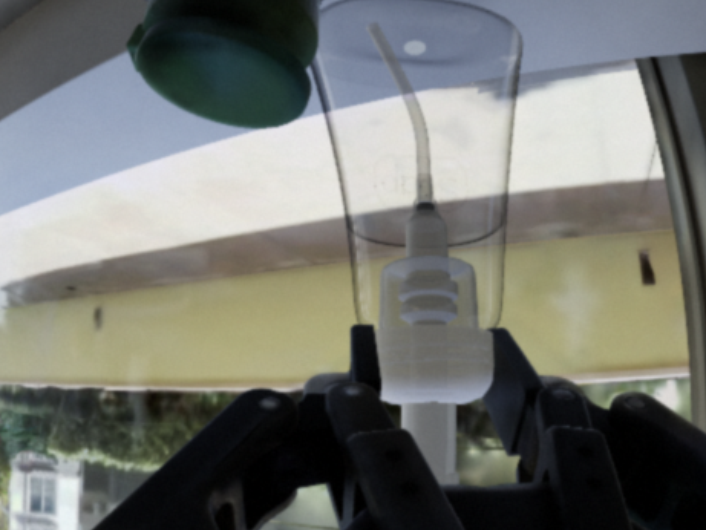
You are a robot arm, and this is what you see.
(1) Estimate the distance between the camera and the spot at (524, 500). (in cm) Use a full sentence.
Solution: From the viewpoint of this photo, the spot at (524, 500) is 9.0 cm away.
(2) From the camera, how far is the spot at (228, 503)? (in cm) Use a full sentence.
Solution: The picture puts the spot at (228, 503) at a depth of 9.6 cm.
(3) Which one is more distant from the lens: the spot at (526, 523) or the spot at (5, 193)? Use a full sentence.
Solution: In this photo, of the spot at (526, 523) and the spot at (5, 193), the more distant one is the spot at (5, 193).
